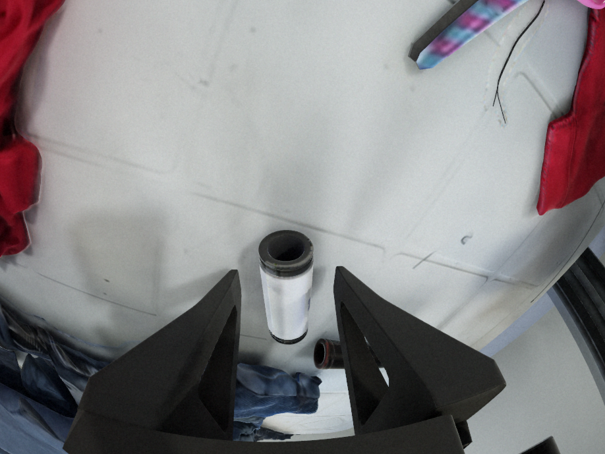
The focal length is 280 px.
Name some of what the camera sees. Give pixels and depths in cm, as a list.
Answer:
- white thread spool [285, 313]: 10.8 cm

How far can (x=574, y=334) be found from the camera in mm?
292

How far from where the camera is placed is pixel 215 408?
0.256ft

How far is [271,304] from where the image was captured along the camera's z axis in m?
0.107

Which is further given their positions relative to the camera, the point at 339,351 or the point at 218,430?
the point at 339,351

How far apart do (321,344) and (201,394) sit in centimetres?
9.6

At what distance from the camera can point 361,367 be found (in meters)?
0.090

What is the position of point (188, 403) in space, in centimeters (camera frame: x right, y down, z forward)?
(-2.4, 3.8, 4.7)

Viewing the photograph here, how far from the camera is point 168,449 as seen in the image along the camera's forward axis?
0.030m

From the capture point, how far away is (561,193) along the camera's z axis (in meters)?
0.098

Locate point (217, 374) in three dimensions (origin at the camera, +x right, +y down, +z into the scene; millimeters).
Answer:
(-30, 53, 86)

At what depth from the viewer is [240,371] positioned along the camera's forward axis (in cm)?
15.6

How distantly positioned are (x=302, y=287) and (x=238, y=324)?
0.099ft

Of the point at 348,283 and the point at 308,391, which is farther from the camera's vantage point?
the point at 308,391

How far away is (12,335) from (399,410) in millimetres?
249

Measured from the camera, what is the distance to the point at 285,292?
0.098 metres

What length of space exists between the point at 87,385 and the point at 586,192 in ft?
0.729

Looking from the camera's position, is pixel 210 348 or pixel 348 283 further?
pixel 348 283
